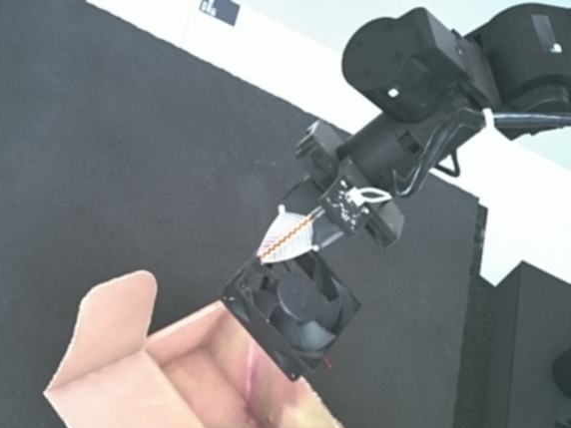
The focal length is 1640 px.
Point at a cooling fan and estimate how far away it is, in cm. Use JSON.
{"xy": [269, 320], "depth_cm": 127.4}
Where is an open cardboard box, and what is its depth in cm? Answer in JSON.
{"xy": [213, 401], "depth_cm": 148.8}
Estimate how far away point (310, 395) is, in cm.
143.8
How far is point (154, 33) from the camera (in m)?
1.732
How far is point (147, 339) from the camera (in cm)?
138.7
